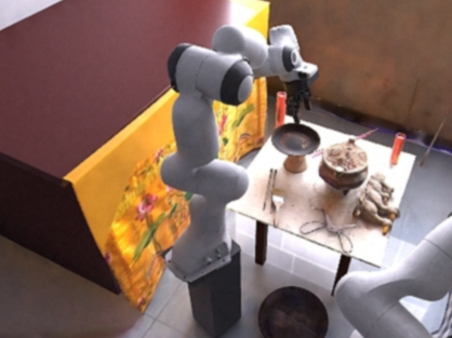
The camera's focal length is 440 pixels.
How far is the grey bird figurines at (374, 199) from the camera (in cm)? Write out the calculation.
True size ≈ 14.2 cm
Edge pixels: (361, 194), (397, 208)
Size in the image = √((397 - 361)² + (208 - 194)²) = 39 px
Depth = focal length × true size / size in the image = 440 × 14.2 / 39 = 160.2 cm
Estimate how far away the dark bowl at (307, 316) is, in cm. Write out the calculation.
True size ≈ 28.2 cm
Edge pixels: (258, 320), (328, 320)
Size in the image = 328 - 258 = 70 px
Depth = focal length × true size / size in the image = 440 × 28.2 / 70 = 177.3 cm
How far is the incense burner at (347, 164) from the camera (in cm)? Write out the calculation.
True size ≈ 19.4 cm
Edge pixels: (322, 180), (366, 152)
Size in the image = √((366 - 322)² + (180 - 152)²) = 52 px
Depth = focal length × true size / size in the image = 440 × 19.4 / 52 = 164.2 cm
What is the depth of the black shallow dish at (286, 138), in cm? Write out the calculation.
True size ≈ 19.1 cm
Edge pixels: (271, 139), (321, 139)
Size in the image = 321 - 271 = 50 px
Depth = focal length × true size / size in the image = 440 × 19.1 / 50 = 168.1 cm
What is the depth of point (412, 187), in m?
2.440
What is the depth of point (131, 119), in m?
1.398
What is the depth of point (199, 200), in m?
1.311
